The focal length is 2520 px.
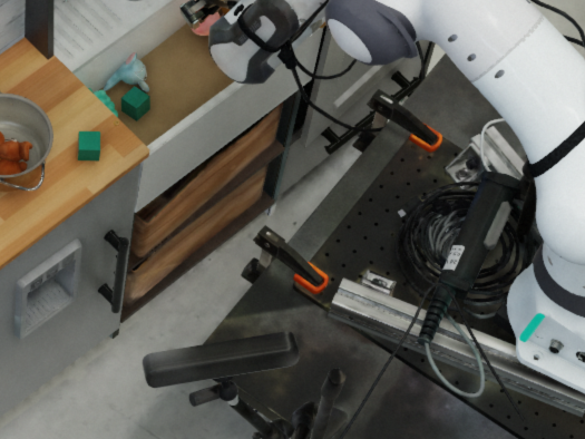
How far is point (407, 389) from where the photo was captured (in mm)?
3119

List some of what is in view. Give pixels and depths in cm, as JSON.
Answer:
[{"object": "orange brown toy", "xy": [6, 164], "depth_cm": 332.0}]

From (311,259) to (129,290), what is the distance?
0.683m

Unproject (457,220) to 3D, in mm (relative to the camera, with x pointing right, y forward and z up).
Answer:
(208, 3185, -1)

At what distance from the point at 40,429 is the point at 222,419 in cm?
27.8

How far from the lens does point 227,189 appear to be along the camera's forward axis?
3.803 m

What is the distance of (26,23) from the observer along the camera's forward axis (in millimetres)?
3436

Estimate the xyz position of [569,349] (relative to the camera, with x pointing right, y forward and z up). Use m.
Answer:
(0.335, 3.055, -0.157)

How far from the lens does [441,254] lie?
315.8 centimetres

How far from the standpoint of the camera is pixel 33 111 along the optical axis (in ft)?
10.995

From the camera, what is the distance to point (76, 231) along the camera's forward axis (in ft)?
11.242

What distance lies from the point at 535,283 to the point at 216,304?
1004 mm

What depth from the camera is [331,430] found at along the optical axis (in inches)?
120.52

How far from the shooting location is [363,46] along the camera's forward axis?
9.320ft
